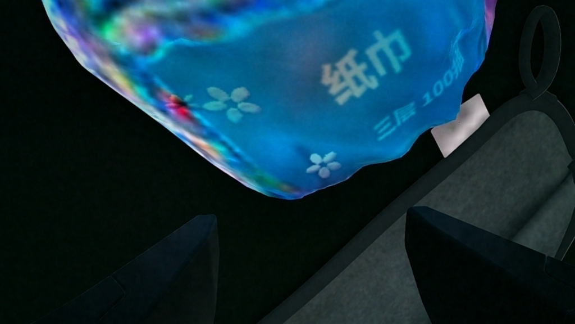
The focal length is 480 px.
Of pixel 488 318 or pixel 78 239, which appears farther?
pixel 78 239

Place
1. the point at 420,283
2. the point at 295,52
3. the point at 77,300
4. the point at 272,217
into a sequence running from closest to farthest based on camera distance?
the point at 77,300, the point at 420,283, the point at 295,52, the point at 272,217

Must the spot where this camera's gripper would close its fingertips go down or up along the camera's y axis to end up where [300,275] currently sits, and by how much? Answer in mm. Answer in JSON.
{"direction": "down", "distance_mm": 34}

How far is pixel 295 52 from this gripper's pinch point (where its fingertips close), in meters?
0.06

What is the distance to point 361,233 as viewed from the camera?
0.681 feet

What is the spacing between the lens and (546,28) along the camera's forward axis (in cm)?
19.7

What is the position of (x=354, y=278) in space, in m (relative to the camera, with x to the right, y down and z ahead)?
(0.029, 0.051, 0.212)

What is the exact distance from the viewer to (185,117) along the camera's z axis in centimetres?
16.1

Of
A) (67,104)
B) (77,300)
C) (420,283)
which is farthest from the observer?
(67,104)

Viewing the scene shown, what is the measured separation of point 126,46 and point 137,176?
0.187 feet

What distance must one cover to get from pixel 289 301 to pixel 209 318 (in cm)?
11.9

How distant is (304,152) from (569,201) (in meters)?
0.13

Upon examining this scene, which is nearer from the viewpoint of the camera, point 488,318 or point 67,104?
point 488,318

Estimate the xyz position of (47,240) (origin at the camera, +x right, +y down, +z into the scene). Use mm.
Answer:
(-91, 30, 182)

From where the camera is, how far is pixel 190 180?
0.19m

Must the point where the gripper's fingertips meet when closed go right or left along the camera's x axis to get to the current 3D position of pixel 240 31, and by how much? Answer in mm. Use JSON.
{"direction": "left", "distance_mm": 19}

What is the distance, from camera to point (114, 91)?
172 millimetres

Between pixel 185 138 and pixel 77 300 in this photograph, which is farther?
pixel 185 138

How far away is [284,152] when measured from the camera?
0.522ft

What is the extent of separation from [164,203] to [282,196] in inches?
1.94

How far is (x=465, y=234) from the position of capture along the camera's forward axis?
0.09 m

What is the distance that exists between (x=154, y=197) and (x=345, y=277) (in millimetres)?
89

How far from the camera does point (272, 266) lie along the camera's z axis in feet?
0.68

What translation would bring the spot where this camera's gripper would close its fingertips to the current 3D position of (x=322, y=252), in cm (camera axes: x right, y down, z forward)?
(0.9, 2.3, 9.9)

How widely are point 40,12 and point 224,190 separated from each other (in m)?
0.09

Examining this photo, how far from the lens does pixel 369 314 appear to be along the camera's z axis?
219 mm

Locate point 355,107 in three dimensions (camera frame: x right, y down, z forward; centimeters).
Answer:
(2.1, -1.7, 14.8)
